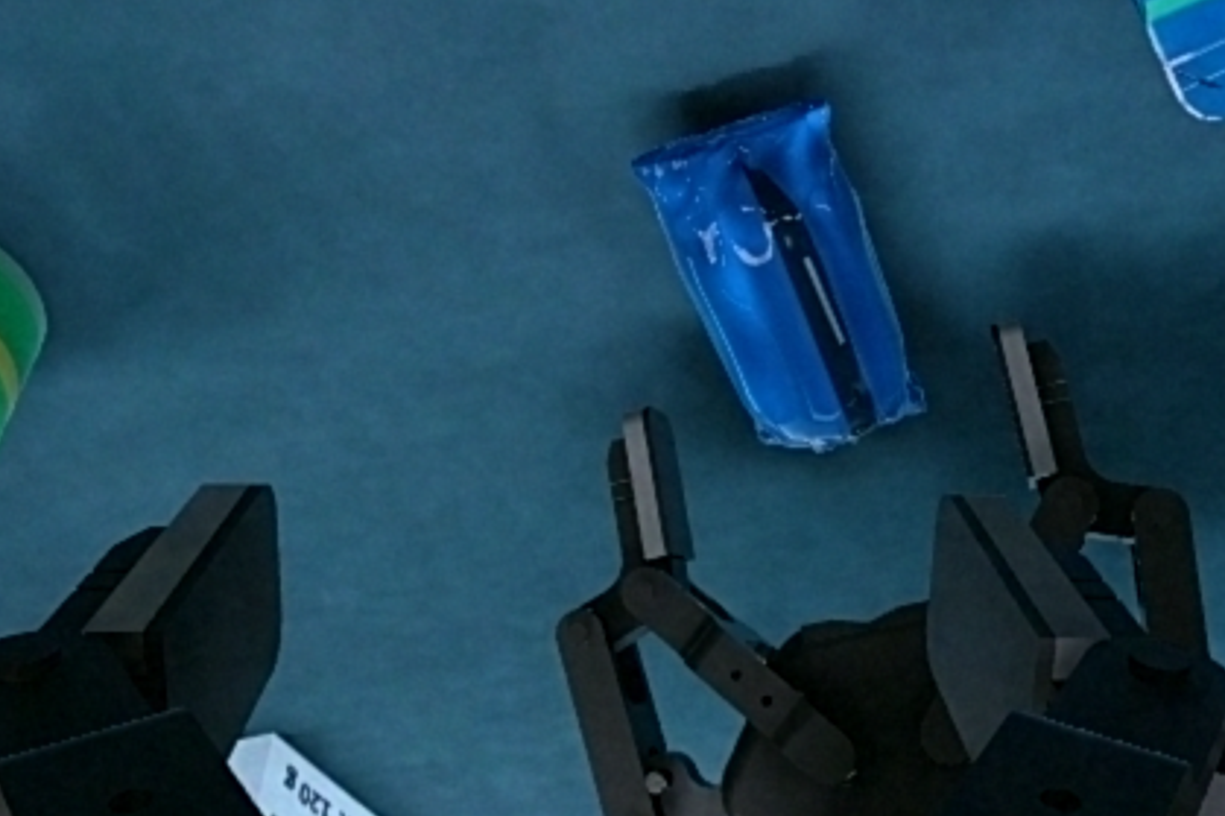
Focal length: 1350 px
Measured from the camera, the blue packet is 29.0 centimeters away.
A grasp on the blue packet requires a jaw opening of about 4.3 centimeters.
